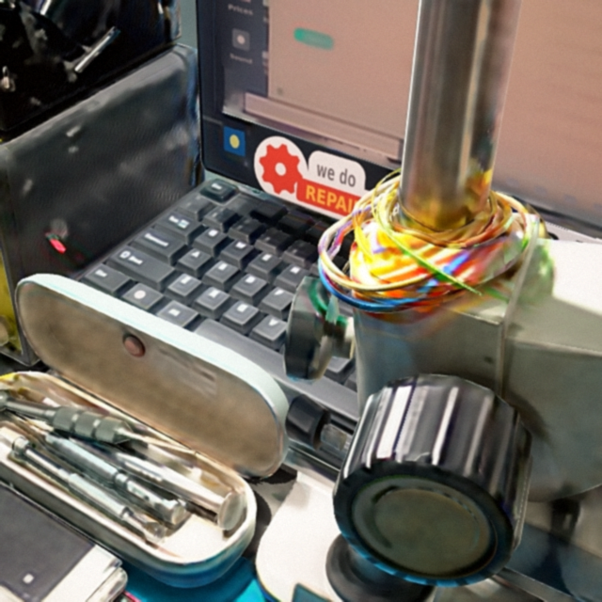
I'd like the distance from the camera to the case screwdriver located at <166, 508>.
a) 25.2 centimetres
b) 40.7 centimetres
b
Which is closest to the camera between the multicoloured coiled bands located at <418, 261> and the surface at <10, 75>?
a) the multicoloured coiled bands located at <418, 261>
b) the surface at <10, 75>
a
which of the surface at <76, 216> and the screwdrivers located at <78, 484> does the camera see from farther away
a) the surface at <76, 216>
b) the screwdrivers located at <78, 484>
a
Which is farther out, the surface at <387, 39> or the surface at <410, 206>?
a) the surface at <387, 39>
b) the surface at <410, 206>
a
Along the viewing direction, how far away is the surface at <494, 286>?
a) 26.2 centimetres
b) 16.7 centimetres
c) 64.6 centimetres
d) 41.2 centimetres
a
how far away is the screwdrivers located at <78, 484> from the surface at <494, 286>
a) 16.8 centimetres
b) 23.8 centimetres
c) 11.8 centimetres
b
